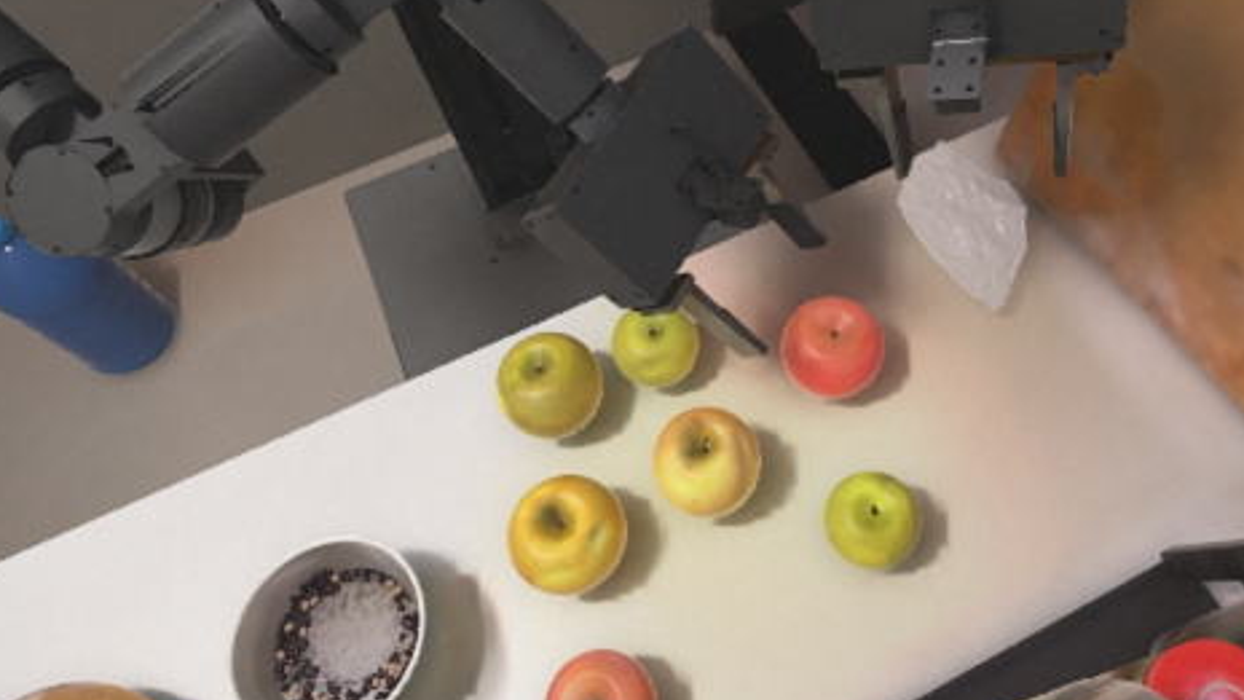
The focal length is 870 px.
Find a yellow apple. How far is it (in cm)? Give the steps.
Pixel: (719, 451)
Endpoints: (667, 501), (745, 423)
Apparent size = √((745 - 667)² + (501 - 423)²) = 110 px
Actual size ≈ 7.4 cm
Depth = focal length · actual size / apparent size = 870 · 7.4 / 110 = 58.5 cm
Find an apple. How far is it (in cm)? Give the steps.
Pixel: (561, 366)
Endpoints: (496, 386), (603, 386)
Apparent size = 603 - 496 = 107 px
Actual size ≈ 7.6 cm
Depth = focal length · actual size / apparent size = 870 · 7.6 / 107 = 61.8 cm
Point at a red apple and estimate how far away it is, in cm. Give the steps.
Pixel: (845, 347)
Endpoints: (780, 347), (884, 347)
Apparent size = 884 - 780 = 104 px
Actual size ≈ 7.5 cm
Depth = focal length · actual size / apparent size = 870 · 7.5 / 104 = 62.7 cm
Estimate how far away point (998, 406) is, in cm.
65.9
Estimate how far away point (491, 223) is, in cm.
132.6
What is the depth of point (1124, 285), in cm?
69.3
